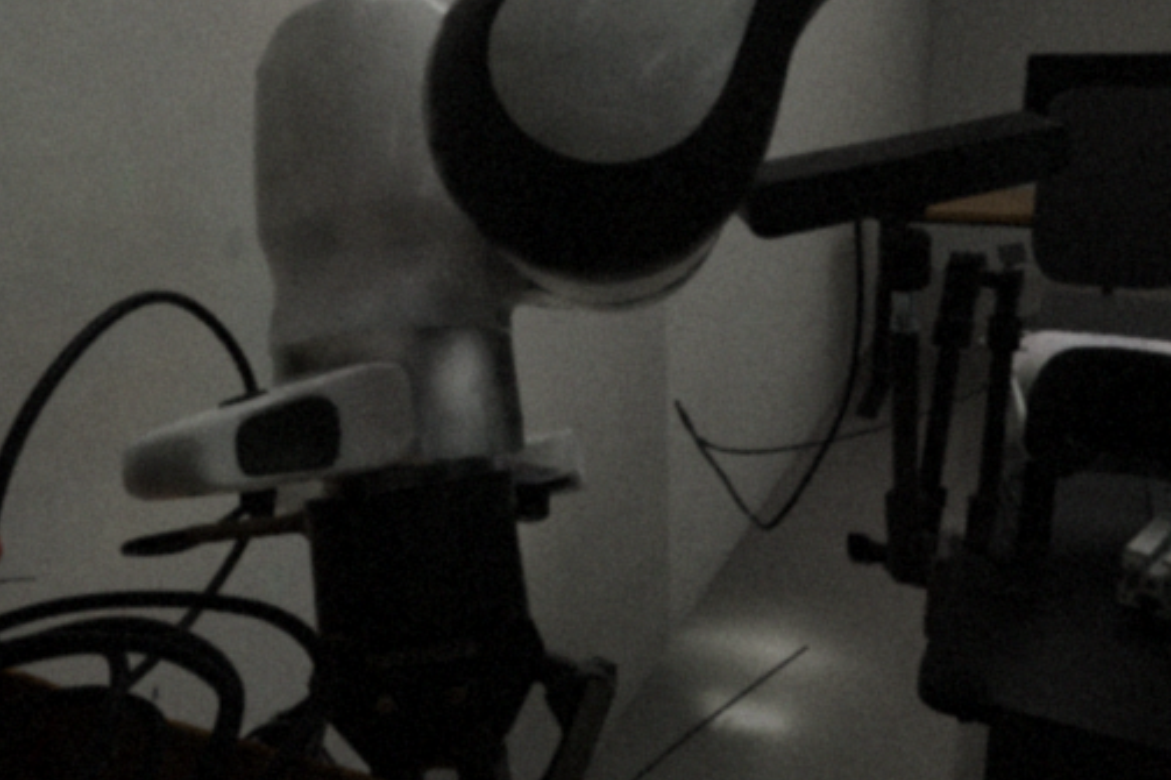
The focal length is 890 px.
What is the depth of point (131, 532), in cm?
67.5
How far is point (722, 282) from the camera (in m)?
1.954
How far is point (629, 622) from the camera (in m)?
1.628
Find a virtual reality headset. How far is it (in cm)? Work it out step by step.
Pixel: (1125, 424)
Opposite edges: (1156, 479), (1168, 342)
Apparent span = √((1168 - 1156)² + (479 - 342)²) = 138 px
Physical span ≈ 10.0 cm
Distance = focal length · physical span / apparent span = 890 · 10.0 / 138 = 64.5 cm
